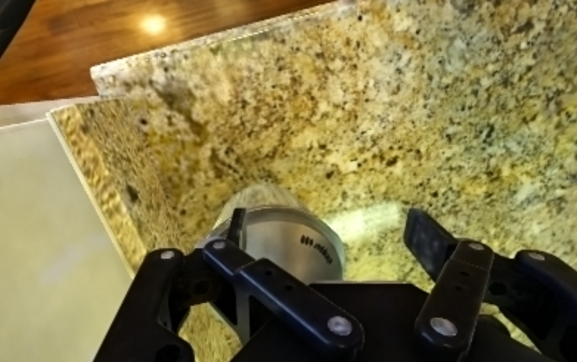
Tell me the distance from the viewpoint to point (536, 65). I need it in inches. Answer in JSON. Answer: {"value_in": 14.5}
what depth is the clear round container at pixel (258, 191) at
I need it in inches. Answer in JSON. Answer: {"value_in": 12.3}
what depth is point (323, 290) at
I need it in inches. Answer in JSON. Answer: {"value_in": 3.7}
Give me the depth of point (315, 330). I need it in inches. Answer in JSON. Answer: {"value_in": 2.8}
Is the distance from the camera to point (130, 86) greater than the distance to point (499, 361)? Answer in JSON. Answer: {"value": true}
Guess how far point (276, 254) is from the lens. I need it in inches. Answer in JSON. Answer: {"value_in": 9.0}
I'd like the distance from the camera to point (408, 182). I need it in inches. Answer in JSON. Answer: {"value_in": 15.4}
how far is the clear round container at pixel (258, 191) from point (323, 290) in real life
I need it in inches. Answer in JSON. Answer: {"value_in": 8.9}
